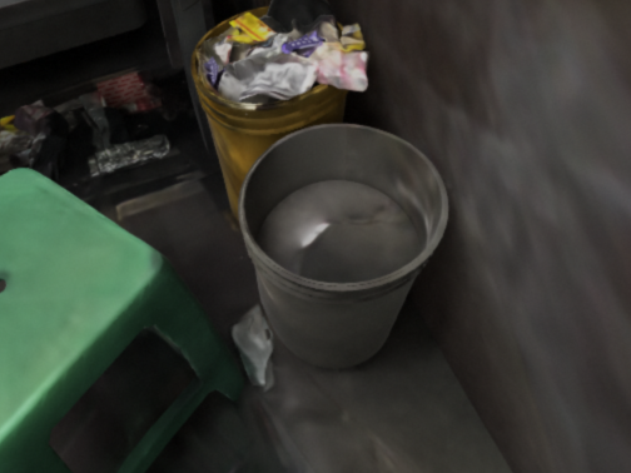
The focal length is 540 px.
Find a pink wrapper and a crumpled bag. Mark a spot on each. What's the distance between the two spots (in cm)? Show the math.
Pink wrapper: pixel (352, 71), depth ≈ 80.0 cm
Crumpled bag: pixel (297, 78), depth ≈ 80.9 cm
Gap across the image ≈ 8.1 cm
Depth gap = 80.9 - 80.0 = 0.9 cm
Straight-line distance = √(gap across the image² + depth gap²) = √(8.1² + 0.9²) = 8.1 cm
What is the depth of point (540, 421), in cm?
71.8
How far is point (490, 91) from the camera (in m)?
0.611
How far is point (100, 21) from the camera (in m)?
1.457
